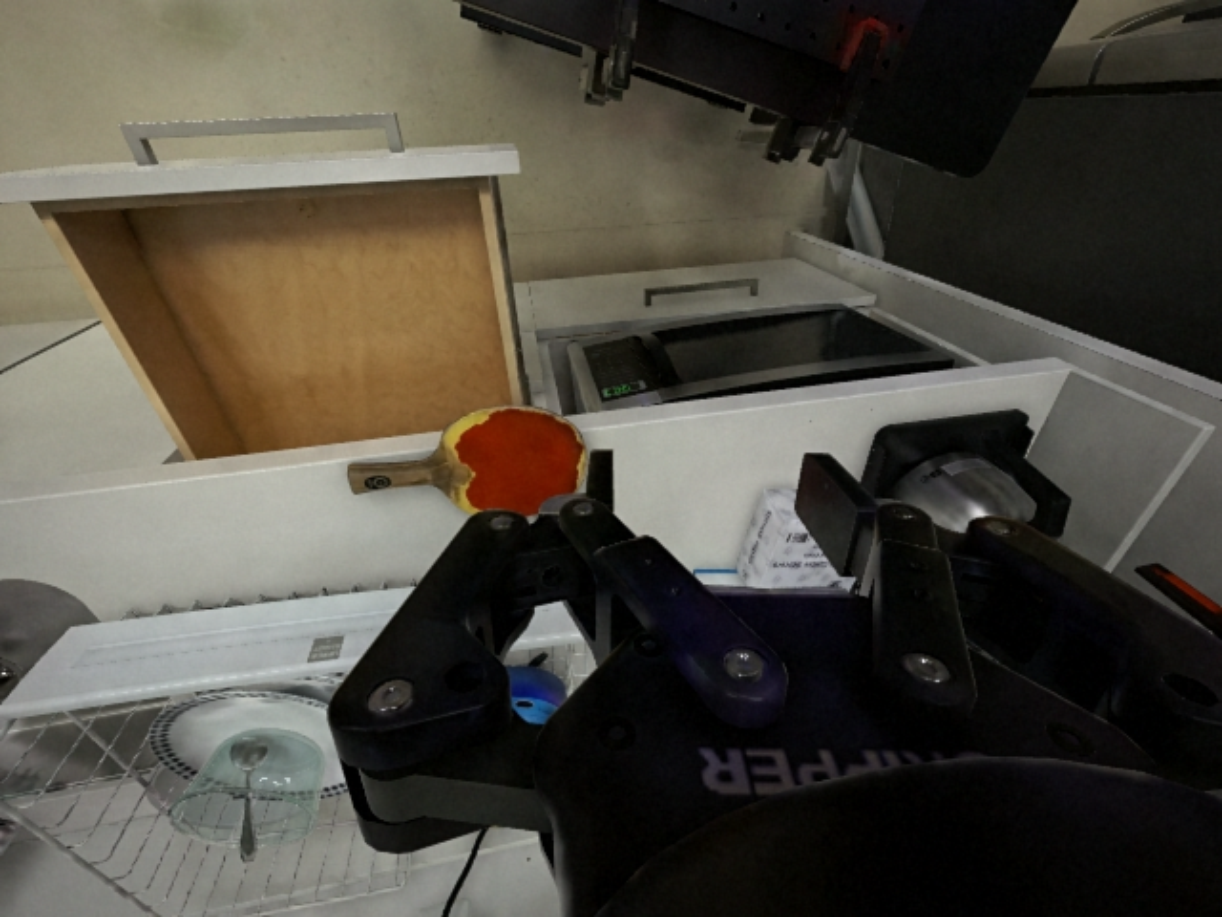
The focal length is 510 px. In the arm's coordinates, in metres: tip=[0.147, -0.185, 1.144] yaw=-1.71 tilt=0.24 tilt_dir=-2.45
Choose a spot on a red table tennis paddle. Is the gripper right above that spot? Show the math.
Red table tennis paddle: at (476, 457)
Where the gripper would land: (531, 174)
Offset right in the picture: about -0.115 m
Offset up in the picture: about -0.209 m
Picture right, in the arm's axes = (cos(yaw), sin(yaw)) = (cos(-1.71), sin(-1.71)) = (-0.139, -0.990)
Picture up, in the arm's axes = (-sin(yaw), cos(yaw)) = (0.990, -0.139)
Move = offset right * picture right + offset up * picture up = -0.115 * (-0.139, -0.990) + (-0.209) * (0.990, -0.139) = (-0.191, 0.143) m
New position = tip + move = (0.147, -0.185) + (-0.191, 0.143) = (-0.044, -0.042) m
Distance to move = sqrt((-0.191)^2 + 0.143^2) = 0.239 m
Lined up (within 0.02 m)? 0.239 >= 0.02, so no
